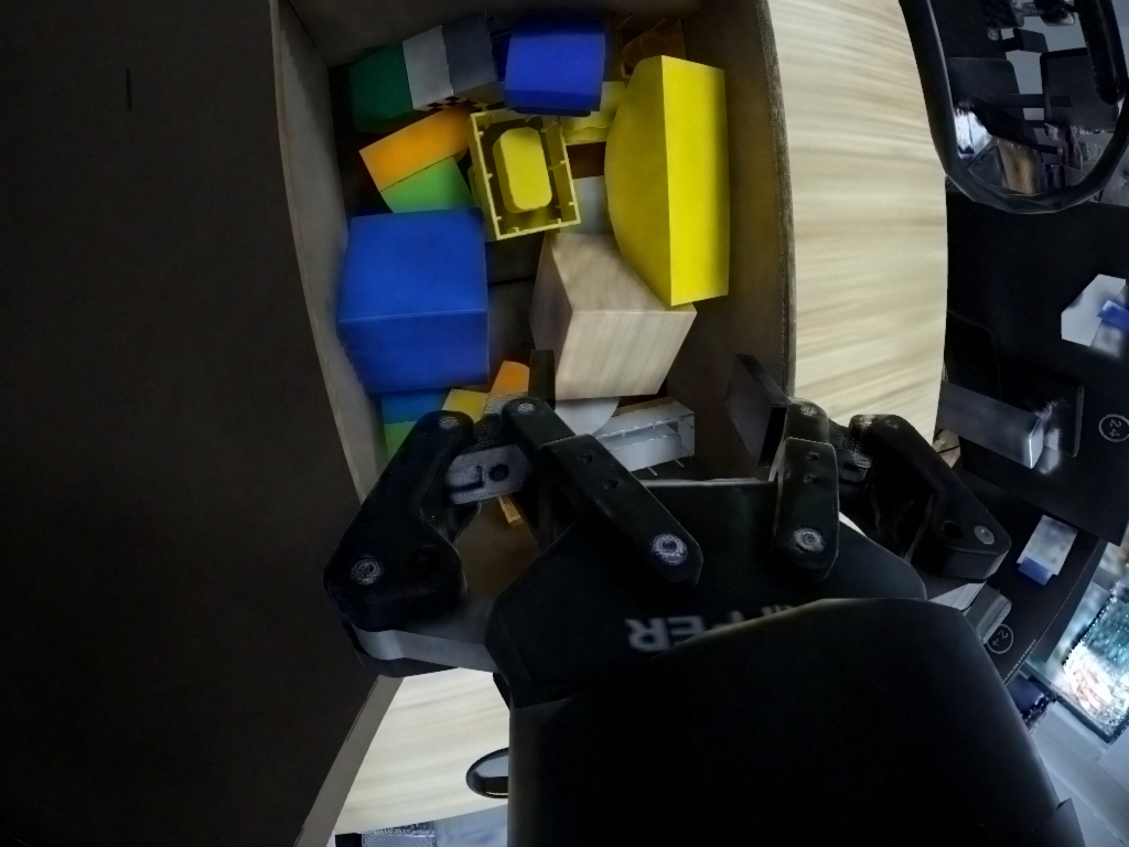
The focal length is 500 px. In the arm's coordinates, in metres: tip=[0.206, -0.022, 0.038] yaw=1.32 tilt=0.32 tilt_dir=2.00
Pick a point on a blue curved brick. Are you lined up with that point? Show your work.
Blue curved brick: at (537, 64)
Going straight down, the gripper lands at: (612, 353)
Offset right in the image ≈ -0.036 m
Offset up in the image ≈ 0.103 m
Image right, in the arm's axes = (cos(yaw), sin(yaw)) = (cos(1.32), sin(1.32)) = (0.248, 0.969)
Image up, in the arm's axes = (-sin(yaw), cos(yaw)) = (-0.969, 0.248)
Move = offset right * image right + offset up * image up = -0.036 * (0.248, 0.969) + 0.103 * (-0.969, 0.248) = (-0.109, -0.009) m
Target = tip + move = (0.206, -0.022) + (-0.109, -0.009) = (0.097, -0.031) m
Length of the move = sqrt((-0.109)^2 + (-0.009)^2) = 0.109 m
Lined up (within 0.02 m)? 0.109 >= 0.02, so no
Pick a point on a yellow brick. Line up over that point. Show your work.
Yellow brick: at (539, 199)
Going straight down, the gripper lands at: (612, 353)
Offset right in the image ≈ -0.030 m
Offset up in the image ≈ 0.058 m
Image right, in the arm's axes = (cos(yaw), sin(yaw)) = (cos(1.32), sin(1.32)) = (0.248, 0.969)
Image up, in the arm's axes = (-sin(yaw), cos(yaw)) = (-0.969, 0.248)
Move = offset right * image right + offset up * image up = -0.030 * (0.248, 0.969) + 0.058 * (-0.969, 0.248) = (-0.064, -0.015) m
Target = tip + move = (0.206, -0.022) + (-0.064, -0.015) = (0.142, -0.037) m
Length of the move = sqrt((-0.064)^2 + (-0.015)^2) = 0.066 m
Already lined up (within 0.02 m)? 0.066 >= 0.02, so no
